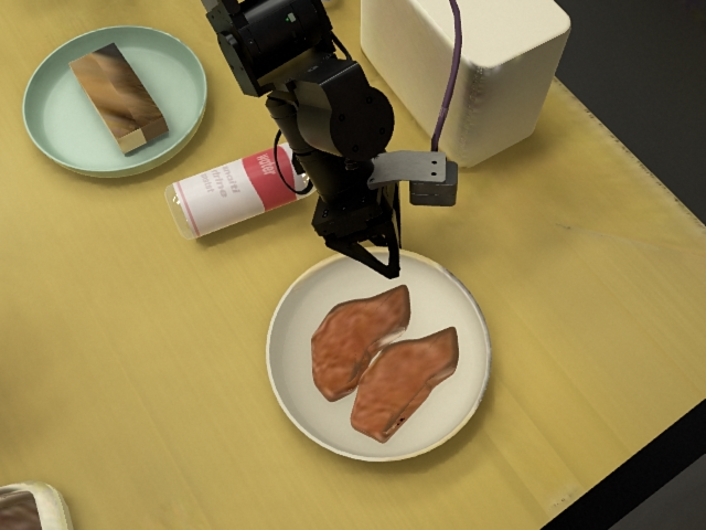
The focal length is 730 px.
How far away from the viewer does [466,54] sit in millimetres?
656

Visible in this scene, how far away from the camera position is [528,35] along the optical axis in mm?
664

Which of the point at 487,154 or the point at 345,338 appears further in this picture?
the point at 487,154

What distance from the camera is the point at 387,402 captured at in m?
0.655

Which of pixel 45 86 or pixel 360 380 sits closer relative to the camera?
pixel 360 380

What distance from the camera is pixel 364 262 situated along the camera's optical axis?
69.1 cm

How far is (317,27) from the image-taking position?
1.921ft

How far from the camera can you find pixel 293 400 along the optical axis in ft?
2.216

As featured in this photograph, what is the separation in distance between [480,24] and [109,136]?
423mm

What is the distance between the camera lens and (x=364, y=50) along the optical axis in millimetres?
850

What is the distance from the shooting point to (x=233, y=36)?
569 millimetres

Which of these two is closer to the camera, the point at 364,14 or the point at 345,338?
the point at 345,338

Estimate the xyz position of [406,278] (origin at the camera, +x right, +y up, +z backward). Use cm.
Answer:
(5.4, -1.4, -73.0)

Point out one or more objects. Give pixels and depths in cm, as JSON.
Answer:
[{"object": "brown rectangular block", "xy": [97, 84], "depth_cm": 80.3}, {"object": "bottle", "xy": [214, 201], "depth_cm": 71.9}]

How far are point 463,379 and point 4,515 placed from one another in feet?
1.385

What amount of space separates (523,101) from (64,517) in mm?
576

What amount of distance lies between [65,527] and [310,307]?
289mm

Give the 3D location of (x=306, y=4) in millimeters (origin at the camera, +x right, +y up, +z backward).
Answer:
(-37, 206, -575)
